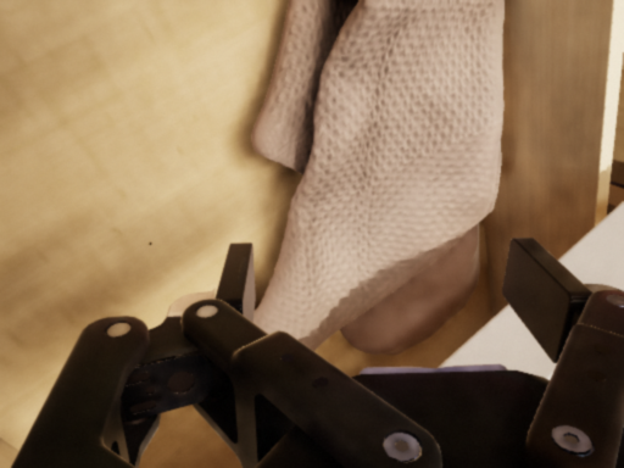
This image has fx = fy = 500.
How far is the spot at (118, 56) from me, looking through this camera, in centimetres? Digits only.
20.8
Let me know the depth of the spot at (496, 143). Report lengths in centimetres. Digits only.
27.6
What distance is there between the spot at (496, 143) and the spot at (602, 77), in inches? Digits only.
2.3
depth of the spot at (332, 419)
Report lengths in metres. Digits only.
0.078
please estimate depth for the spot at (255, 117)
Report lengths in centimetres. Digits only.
25.6
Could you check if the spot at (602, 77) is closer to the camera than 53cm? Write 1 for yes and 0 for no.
1
